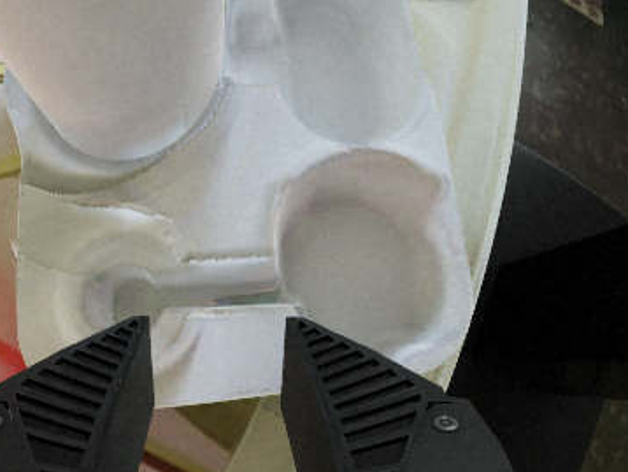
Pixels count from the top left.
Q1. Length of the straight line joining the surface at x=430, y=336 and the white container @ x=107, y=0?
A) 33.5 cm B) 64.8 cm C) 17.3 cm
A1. C) 17.3 cm

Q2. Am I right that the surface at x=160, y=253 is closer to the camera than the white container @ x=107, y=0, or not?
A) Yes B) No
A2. B) No

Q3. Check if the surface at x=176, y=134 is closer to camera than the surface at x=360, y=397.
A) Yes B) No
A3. B) No

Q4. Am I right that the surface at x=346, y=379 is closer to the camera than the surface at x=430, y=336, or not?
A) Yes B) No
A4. A) Yes

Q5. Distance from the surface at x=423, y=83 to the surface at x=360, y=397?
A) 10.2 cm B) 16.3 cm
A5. B) 16.3 cm

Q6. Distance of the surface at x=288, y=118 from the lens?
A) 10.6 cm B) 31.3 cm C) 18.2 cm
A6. C) 18.2 cm

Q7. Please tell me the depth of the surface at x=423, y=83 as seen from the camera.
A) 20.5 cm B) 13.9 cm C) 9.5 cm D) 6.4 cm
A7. A) 20.5 cm

